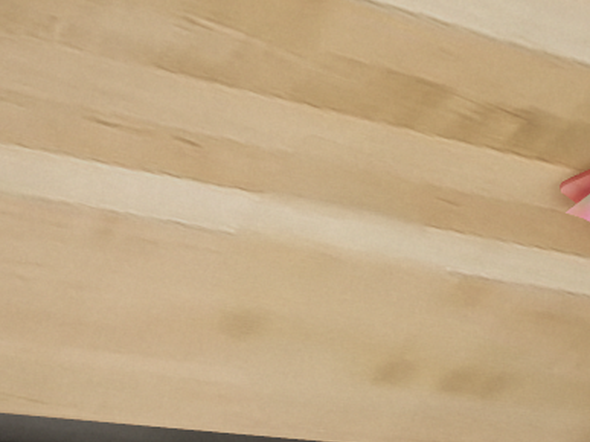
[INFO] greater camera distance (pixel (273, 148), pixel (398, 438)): Pixel (398, 438).
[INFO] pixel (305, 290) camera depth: 527 millimeters.
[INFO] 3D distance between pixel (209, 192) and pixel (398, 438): 285 millimeters.
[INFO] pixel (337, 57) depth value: 404 millimeters.
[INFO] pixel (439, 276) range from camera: 539 millimeters.
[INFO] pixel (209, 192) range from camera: 454 millimeters.
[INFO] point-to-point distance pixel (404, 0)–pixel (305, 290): 178 millimeters.
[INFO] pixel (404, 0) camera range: 387 millimeters.
